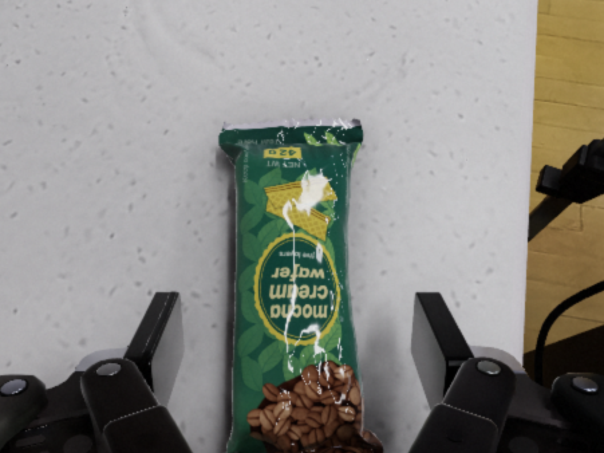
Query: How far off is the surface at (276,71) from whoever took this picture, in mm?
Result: 236mm
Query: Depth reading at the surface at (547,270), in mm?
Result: 1097mm
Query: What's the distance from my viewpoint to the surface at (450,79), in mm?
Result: 234mm
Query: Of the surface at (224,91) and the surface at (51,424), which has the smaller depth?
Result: The surface at (51,424)
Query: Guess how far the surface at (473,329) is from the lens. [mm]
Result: 199mm
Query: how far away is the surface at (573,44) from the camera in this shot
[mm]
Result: 1274mm
